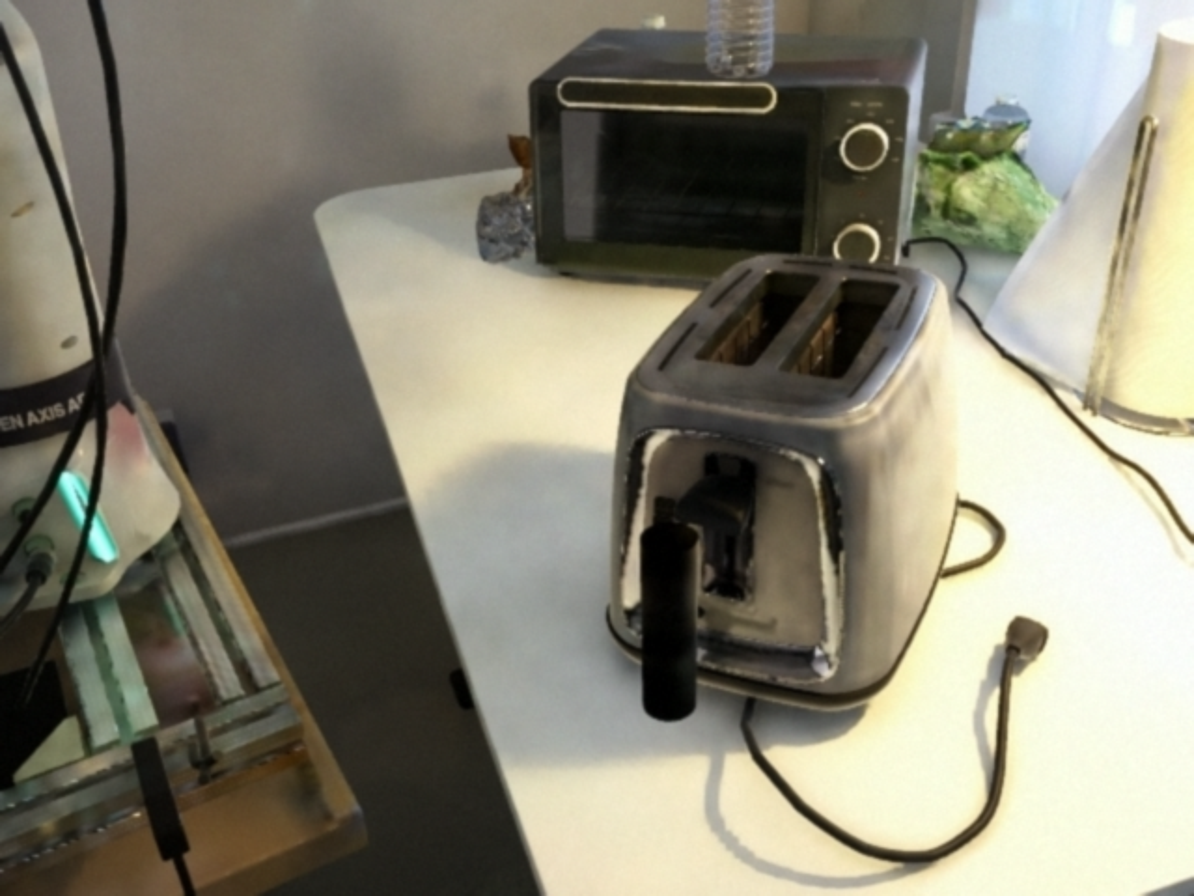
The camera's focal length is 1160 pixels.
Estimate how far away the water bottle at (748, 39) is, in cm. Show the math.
Real size ~ 6.2 cm
Edge pixels: (705, 39), (774, 39)
Size in the image = 774 - 705 = 69 px
Depth = focal length * real size / size in the image = 1160 * 6.2 / 69 = 104.2 cm
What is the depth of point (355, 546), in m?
2.09
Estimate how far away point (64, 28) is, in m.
1.63
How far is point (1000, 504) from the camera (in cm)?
82.2
